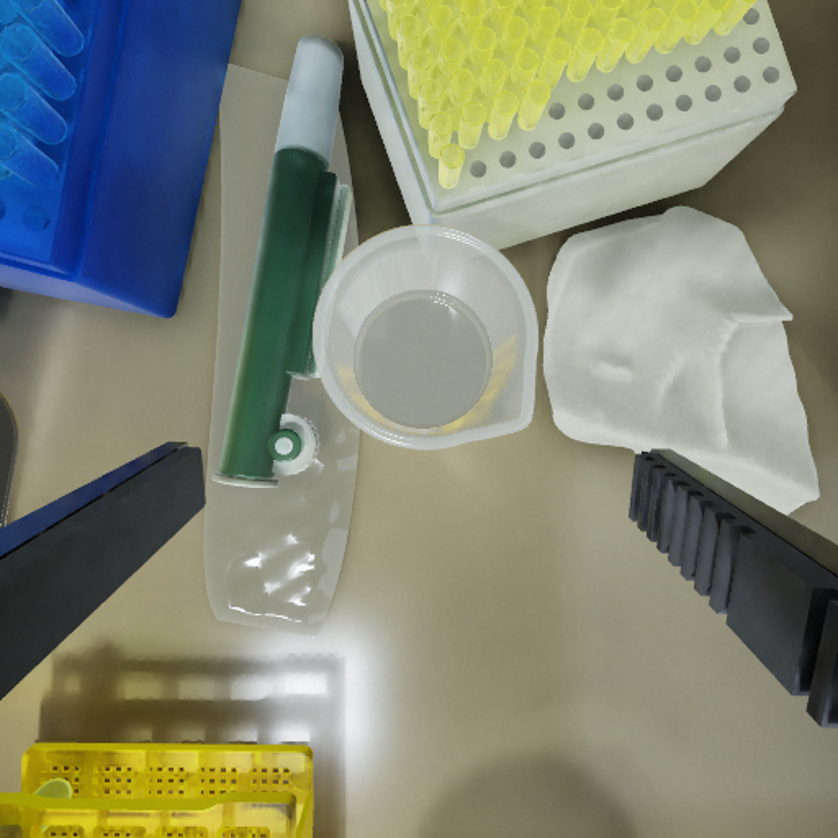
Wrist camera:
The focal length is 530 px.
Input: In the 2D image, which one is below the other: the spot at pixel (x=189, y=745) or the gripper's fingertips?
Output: the spot at pixel (x=189, y=745)
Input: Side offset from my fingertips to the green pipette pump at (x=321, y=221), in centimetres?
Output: left 3.6 cm
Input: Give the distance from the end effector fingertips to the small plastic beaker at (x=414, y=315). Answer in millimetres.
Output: 111 mm
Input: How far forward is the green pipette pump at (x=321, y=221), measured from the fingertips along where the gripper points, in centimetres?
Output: 11.0 cm
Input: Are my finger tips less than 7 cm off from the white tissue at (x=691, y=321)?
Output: nope
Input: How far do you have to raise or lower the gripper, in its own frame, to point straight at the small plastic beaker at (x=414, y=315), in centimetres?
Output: up 2.6 cm
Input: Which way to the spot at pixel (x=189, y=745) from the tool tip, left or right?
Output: left
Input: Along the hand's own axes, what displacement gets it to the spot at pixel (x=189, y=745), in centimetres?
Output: left 8.9 cm, then down 13.5 cm, then forward 7.6 cm
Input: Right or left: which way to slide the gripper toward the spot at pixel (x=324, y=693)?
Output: left
